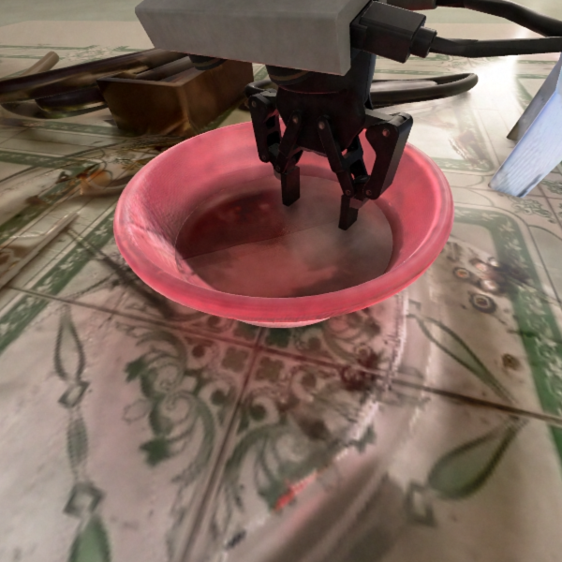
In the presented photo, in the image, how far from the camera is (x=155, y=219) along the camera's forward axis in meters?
0.269

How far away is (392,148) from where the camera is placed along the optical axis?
0.199 m

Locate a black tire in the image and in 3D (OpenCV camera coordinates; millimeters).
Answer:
[381,97], at (180, -329, 511)

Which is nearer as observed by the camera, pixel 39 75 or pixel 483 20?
pixel 39 75

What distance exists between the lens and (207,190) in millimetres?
339

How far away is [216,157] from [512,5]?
281 mm

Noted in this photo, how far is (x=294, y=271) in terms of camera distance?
0.260 metres

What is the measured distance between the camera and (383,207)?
31.0 centimetres

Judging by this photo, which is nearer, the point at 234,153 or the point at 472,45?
the point at 472,45

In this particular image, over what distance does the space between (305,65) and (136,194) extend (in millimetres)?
193

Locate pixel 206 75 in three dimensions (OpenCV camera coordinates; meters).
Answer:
(-0.132, -0.367, 0.507)

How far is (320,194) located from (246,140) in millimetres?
109

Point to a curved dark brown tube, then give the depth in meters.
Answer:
(52,88), 0.462 meters

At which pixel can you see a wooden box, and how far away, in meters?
(163, 107), 0.480 meters

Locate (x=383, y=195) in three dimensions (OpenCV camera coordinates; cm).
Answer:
(11.0, -9.3, 31.0)

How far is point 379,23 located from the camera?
10.3 cm

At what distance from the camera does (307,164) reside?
14.14 inches

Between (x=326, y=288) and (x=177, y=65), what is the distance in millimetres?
622

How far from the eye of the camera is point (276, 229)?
0.981 feet

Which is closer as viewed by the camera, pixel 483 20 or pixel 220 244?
pixel 220 244
